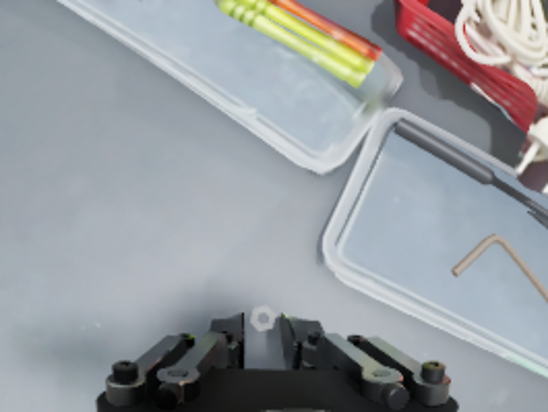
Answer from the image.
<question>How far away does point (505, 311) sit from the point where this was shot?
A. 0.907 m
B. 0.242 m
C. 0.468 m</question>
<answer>B</answer>
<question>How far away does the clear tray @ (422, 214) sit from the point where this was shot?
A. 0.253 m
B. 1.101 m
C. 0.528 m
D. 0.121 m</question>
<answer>A</answer>
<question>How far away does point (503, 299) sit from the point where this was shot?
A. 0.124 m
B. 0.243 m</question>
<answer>B</answer>
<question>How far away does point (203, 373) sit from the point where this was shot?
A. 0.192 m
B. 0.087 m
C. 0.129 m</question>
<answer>C</answer>
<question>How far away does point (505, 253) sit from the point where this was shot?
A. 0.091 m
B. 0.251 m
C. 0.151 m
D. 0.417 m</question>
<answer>B</answer>
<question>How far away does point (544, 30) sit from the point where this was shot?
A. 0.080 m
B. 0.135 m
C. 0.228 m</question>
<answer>C</answer>
